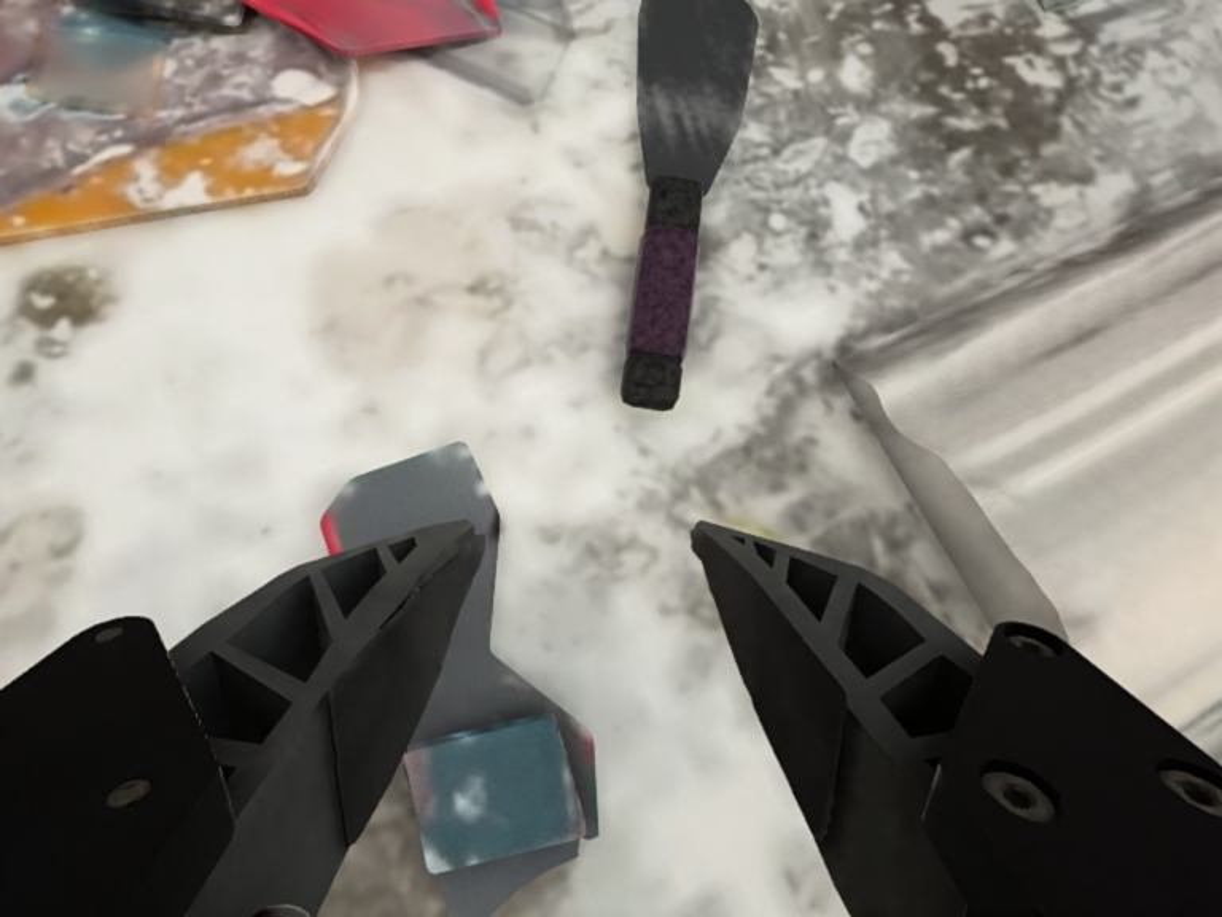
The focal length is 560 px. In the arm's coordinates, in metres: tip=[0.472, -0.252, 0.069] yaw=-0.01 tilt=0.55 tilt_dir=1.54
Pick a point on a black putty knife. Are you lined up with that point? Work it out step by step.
Black putty knife: at (712, 72)
Spot straight below the gripper: (584, 549)
Gap right in the image ≈ 0.043 m
Gap up in the image ≈ 0.173 m
Image right, in the arm's axes = (cos(yaw), sin(yaw)) = (cos(-0.01), sin(-0.01)) = (1.000, -0.010)
Image up, in the arm's axes = (-sin(yaw), cos(yaw)) = (0.010, 1.000)
Move = gap right · image right + gap up · image up = 0.043 · (1.000, -0.010) + 0.173 · (0.010, 1.000) = (0.045, 0.173) m
New position = tip + move = (0.472, -0.252) + (0.045, 0.173) = (0.517, -0.079) m
Distance to move = √(0.045² + 0.173²) = 0.179 m
Lined up (within 0.02 m)? 0.179 ≥ 0.02, so no
